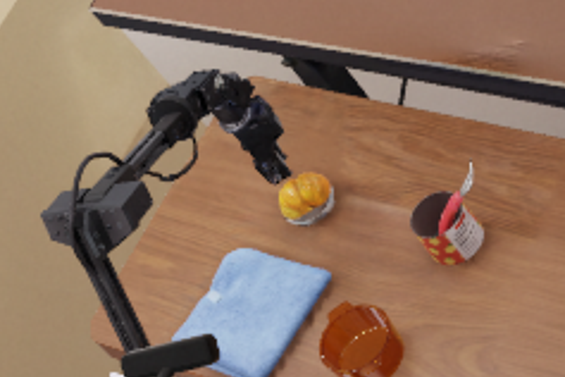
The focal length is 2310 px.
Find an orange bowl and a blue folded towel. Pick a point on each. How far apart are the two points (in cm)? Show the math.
Orange bowl: pixel (354, 335), depth ≈ 251.1 cm
Blue folded towel: pixel (246, 280), depth ≈ 263.2 cm
Offset across the image ≈ 12.1 cm
Depth offset = 263.2 − 251.1 = 12.1 cm
Straight-line distance = √(offset across the image² + depth offset²) = √(12.1² + 12.1²) = 17.1 cm
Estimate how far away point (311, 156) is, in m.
2.714
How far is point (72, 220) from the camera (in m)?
2.278
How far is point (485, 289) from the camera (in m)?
2.459
